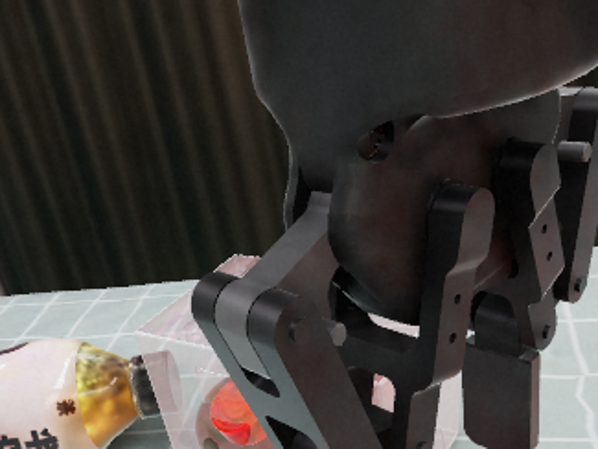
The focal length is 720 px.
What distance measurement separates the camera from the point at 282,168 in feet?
2.490

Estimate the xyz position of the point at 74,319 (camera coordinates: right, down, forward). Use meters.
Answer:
(-0.158, 0.067, 0.492)

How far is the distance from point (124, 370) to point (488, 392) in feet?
0.607

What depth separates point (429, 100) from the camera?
0.132 m

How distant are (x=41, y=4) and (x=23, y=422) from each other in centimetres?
51.5

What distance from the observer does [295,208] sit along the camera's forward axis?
0.151m

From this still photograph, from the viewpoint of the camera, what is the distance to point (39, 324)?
49.5 cm

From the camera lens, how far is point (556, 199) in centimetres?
21.4

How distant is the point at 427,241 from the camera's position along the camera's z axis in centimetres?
15.9

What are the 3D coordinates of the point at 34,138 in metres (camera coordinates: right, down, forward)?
(-0.286, -0.090, 0.777)

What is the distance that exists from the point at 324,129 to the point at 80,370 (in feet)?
0.760

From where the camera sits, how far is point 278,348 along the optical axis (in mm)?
129

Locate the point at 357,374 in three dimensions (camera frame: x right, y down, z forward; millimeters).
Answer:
(15, 38, 181)

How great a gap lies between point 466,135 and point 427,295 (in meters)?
0.035

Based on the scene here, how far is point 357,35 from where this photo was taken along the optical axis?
130 millimetres

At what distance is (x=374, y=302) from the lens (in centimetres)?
16.5
